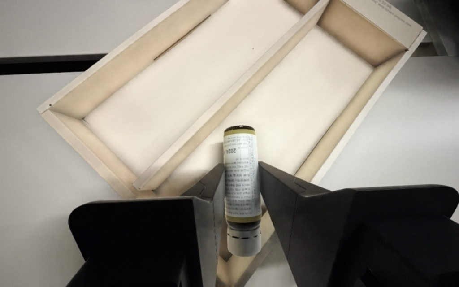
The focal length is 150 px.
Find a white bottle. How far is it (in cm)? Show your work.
Location: (238, 184)
Edges: (240, 125), (244, 230)
Size in pixels = √((244 − 240)² + (230 − 125)²) = 105 px
Real size ≈ 6.3 cm
Depth = focal length × real size ÷ size in pixels = 150 × 6.3 ÷ 105 = 9.0 cm
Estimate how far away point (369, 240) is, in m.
0.036
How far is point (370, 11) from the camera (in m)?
0.144
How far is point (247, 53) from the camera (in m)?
0.156
